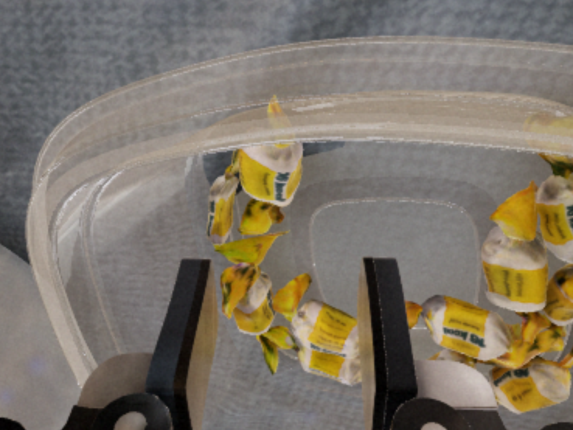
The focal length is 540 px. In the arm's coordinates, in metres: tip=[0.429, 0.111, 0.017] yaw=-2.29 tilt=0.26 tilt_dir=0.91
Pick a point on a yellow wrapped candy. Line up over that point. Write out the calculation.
Yellow wrapped candy: at (264, 163)
Going straight down, the gripper lands at: (332, 169)
Offset right in the picture ~ -0.016 m
Offset up in the picture ~ 0.008 m
Picture right, in the arm's axes = (cos(yaw), sin(yaw)) = (cos(-2.29), sin(-2.29)) = (-0.659, -0.752)
Picture up, in the arm's axes = (-sin(yaw), cos(yaw)) = (0.752, -0.659)
Move = offset right * picture right + offset up * picture up = -0.016 * (-0.659, -0.752) + 0.008 * (0.752, -0.659) = (0.017, 0.007) m
Goal = tip + move = (0.429, 0.111) + (0.017, 0.007) = (0.446, 0.118) m
Distance to move = sqrt(0.017**2 + 0.007**2) = 0.018 m
Lined up before moving (within 0.02 m)? 0.018 < 0.02, so yes
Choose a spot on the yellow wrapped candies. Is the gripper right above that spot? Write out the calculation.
Yellow wrapped candies: at (531, 384)
Going straight down, the gripper lands at: (332, 169)
Offset right in the picture ~ 0.072 m
Offset up in the picture ~ -0.064 m
Picture right, in the arm's axes = (cos(yaw), sin(yaw)) = (cos(-2.29), sin(-2.29)) = (-0.659, -0.752)
Picture up, in the arm's axes = (-sin(yaw), cos(yaw)) = (0.752, -0.659)
Move = offset right * picture right + offset up * picture up = 0.072 * (-0.659, -0.752) + (-0.064) * (0.752, -0.659) = (-0.096, -0.012) m
Goal = tip + move = (0.429, 0.111) + (-0.096, -0.012) = (0.333, 0.099) m
Distance to move = sqrt((-0.096)**2 + (-0.012)**2) = 0.097 m
Lined up (within 0.02 m)? 0.097 >= 0.02, so no
